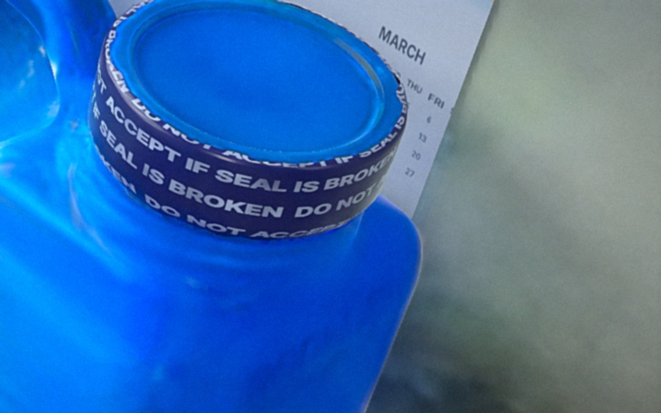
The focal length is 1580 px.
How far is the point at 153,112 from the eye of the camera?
541 millimetres

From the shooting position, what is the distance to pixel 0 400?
592mm

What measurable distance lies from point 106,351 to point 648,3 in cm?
23.5

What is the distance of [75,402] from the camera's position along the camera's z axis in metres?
0.56

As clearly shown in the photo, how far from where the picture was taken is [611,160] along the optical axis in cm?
61.9

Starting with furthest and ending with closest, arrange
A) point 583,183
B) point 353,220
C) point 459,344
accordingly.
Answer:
point 459,344, point 583,183, point 353,220

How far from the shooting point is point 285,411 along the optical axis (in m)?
0.62

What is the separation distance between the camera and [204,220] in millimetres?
548

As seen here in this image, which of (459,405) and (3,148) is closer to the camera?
(3,148)

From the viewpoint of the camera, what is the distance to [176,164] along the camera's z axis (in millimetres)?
539

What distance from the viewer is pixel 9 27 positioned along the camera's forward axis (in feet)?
2.43

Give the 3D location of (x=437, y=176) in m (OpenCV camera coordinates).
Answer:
(0.046, -0.013, 0.674)

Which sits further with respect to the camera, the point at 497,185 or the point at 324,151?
the point at 497,185

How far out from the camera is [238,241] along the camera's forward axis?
0.56m

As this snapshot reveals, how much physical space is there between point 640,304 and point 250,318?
0.17m

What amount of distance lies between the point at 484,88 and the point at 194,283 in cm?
15.4

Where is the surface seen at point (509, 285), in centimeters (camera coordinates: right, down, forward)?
(7.6, 3.3, 67.3)

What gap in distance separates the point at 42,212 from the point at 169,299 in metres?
0.06

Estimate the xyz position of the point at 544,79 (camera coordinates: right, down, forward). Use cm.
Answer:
(8.4, -5.0, 62.4)

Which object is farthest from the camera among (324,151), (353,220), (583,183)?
(583,183)

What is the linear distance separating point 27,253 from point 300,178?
0.361 feet

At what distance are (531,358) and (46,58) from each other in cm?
26.1

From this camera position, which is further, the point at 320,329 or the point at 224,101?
the point at 320,329
